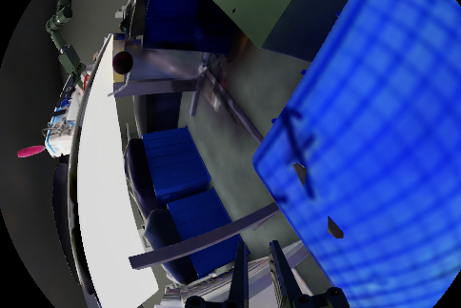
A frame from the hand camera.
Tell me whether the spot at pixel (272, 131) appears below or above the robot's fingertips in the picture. above
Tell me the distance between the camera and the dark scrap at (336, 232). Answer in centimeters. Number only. 17.5
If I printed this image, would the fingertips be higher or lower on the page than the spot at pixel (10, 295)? higher
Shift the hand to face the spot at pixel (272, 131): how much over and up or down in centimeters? right by 2.9, then up by 11.5
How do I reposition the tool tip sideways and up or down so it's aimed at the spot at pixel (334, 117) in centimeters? right by 8.4, then up by 12.7
